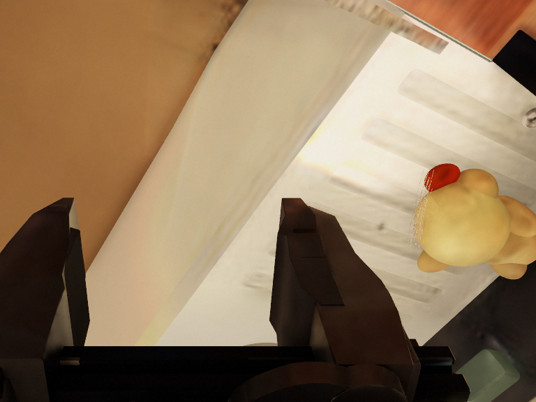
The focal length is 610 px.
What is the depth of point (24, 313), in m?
0.10
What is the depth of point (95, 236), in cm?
33.4
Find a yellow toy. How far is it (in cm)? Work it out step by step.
Pixel: (479, 216)
Edge pixels: (475, 265), (482, 169)
Apparent size = sqrt((482 - 475)^2 + (265 - 169)^2) = 96 px
Actual size: about 3.2 cm
Distance = focal length * actual size / apparent size = 610 * 3.2 / 96 = 20.3 cm
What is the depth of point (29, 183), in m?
0.30
